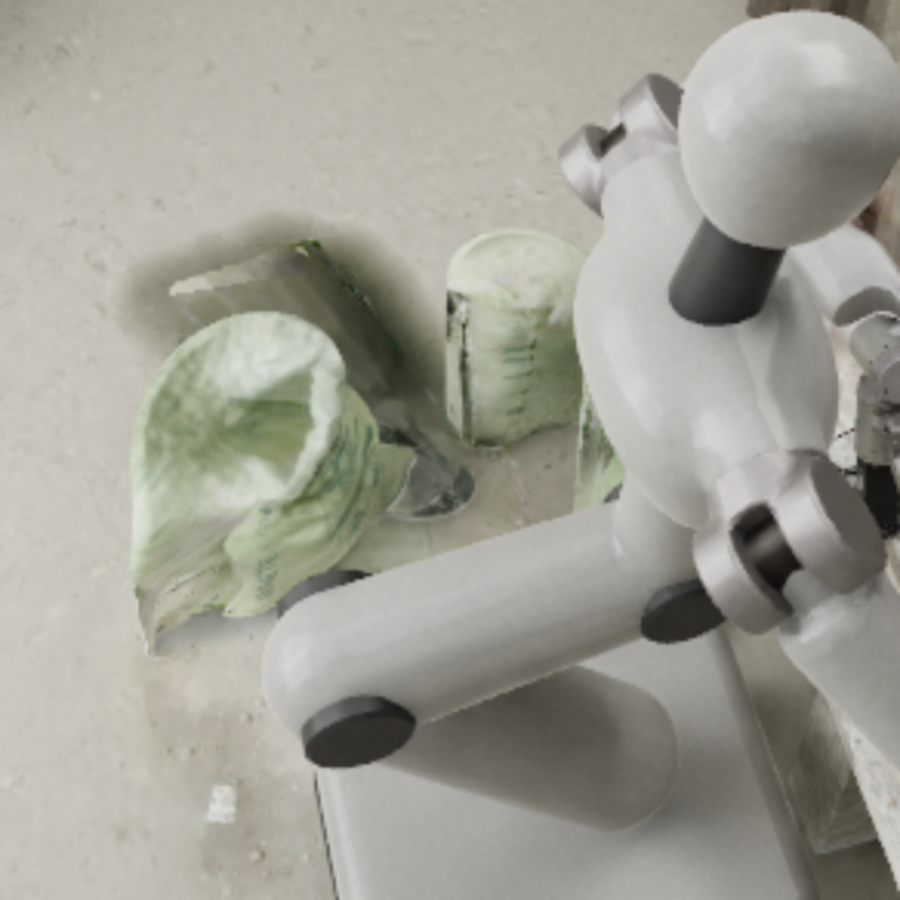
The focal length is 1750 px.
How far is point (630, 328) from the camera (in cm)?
148.4
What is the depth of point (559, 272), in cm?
256.2
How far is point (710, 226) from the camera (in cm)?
142.2
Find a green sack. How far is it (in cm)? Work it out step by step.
Location: (260, 433)
Opposite edges: (132, 546), (350, 387)
Apparent size = sqrt((350 - 132)^2 + (546 - 387)^2) = 270 px
Real size ≈ 36.3 cm
Depth = focal length * real size / apparent size = 1750 * 36.3 / 270 = 235.3 cm
